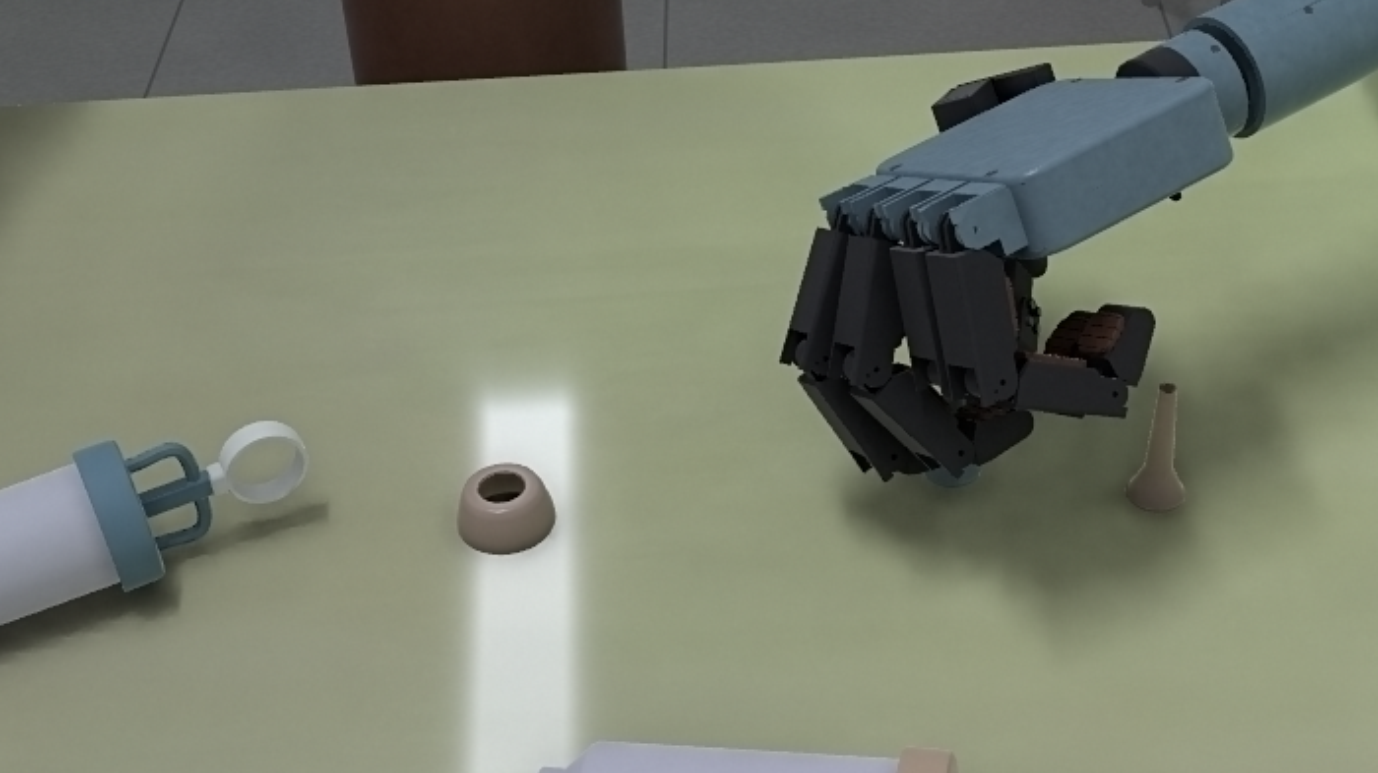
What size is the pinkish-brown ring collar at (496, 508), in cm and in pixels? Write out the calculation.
True span ≈ 3.7 cm
Edge pixels: (456, 508), (554, 508)
Apparent span = 554 - 456 = 98 px
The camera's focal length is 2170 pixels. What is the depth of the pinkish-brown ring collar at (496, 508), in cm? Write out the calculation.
Depth = focal length × true span / apparent span = 2170 × 3.7 / 98 = 81.9 cm
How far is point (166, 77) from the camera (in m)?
2.547
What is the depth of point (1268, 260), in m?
0.960
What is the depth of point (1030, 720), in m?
0.751
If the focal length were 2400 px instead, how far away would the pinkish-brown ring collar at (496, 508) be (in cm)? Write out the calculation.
Depth = focal length × true span / apparent span = 2400 × 3.7 / 98 = 90.6 cm
